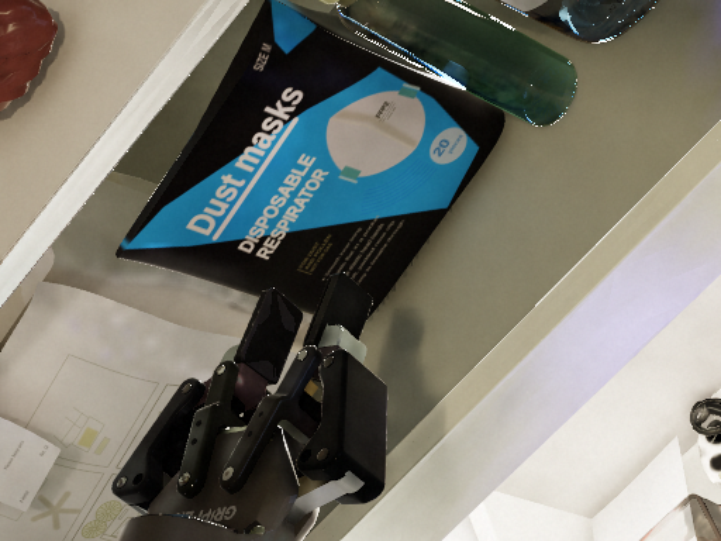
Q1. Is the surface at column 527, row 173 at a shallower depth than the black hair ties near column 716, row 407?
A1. Yes.

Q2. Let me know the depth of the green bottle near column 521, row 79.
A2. 95.2 cm.

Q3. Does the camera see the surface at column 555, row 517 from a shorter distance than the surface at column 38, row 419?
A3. No.

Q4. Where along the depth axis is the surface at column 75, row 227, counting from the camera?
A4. 100.3 cm.

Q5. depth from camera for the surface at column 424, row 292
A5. 102.0 cm.

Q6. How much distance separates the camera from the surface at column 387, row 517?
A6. 101.2 cm.

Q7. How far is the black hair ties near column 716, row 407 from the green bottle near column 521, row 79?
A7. 62.3 cm.

